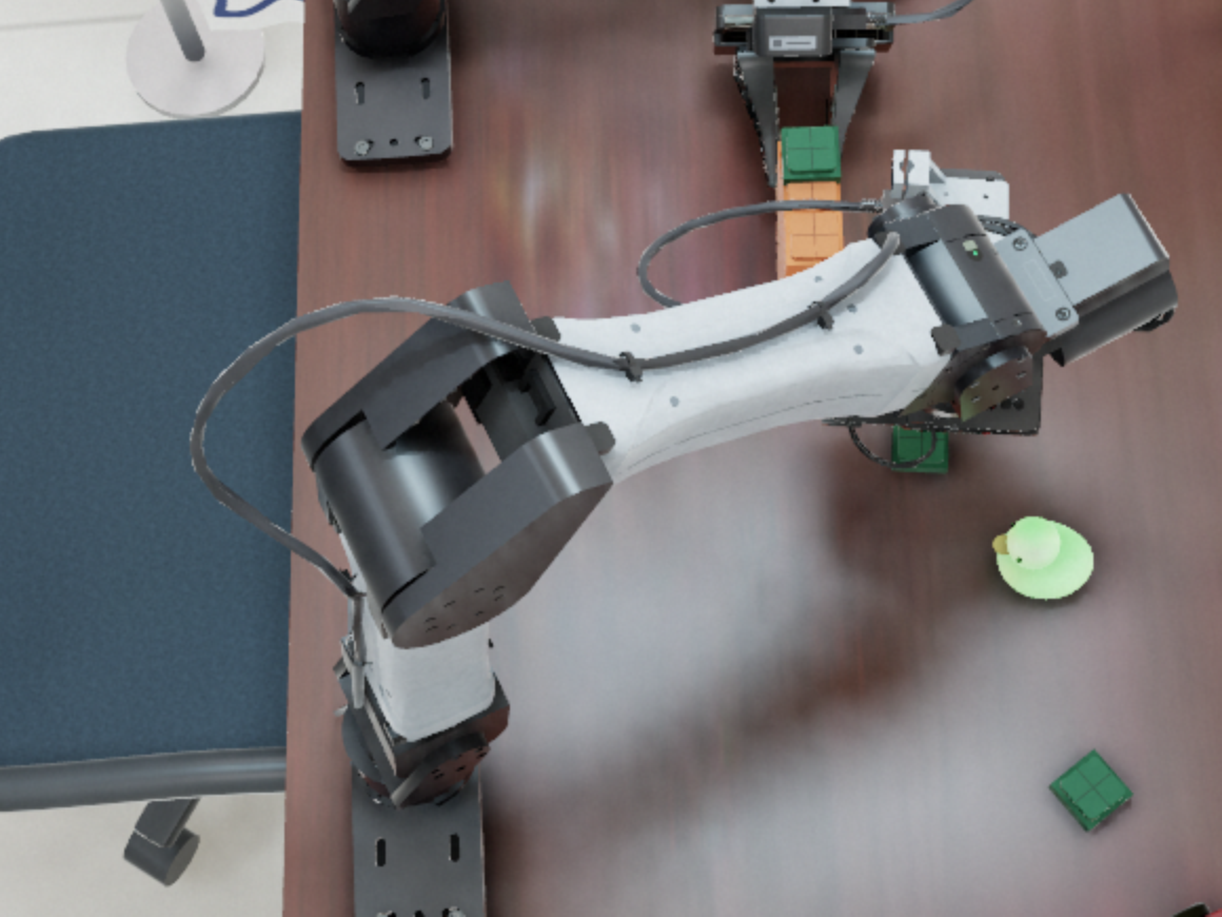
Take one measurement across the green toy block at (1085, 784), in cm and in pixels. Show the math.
Real size ≈ 3.1 cm
Opposite edges: (1071, 767), (1110, 814)
Size in the image = sqrt((1110 - 1071)^2 + (814 - 767)^2) = 61 px
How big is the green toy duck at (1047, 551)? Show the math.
Real size ≈ 4.6 cm
Opposite edges: (1012, 587), (1070, 529)
Size in the image = sqrt((1070 - 1012)^2 + (587 - 529)^2) = 82 px
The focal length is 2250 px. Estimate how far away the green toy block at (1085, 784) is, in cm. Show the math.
Depth = focal length * real size / size in the image = 2250 * 3.1 / 61 = 114.3 cm
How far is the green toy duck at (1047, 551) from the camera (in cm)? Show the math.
Depth = focal length * real size / size in the image = 2250 * 4.6 / 82 = 126.2 cm
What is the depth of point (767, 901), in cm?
120.9
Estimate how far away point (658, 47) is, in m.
1.389
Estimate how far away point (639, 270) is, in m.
1.094
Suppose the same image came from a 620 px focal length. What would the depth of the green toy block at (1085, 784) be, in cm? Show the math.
Depth = focal length * real size / size in the image = 620 * 3.1 / 61 = 31.5 cm
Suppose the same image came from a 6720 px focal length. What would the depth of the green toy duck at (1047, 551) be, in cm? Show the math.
Depth = focal length * real size / size in the image = 6720 * 4.6 / 82 = 377.0 cm
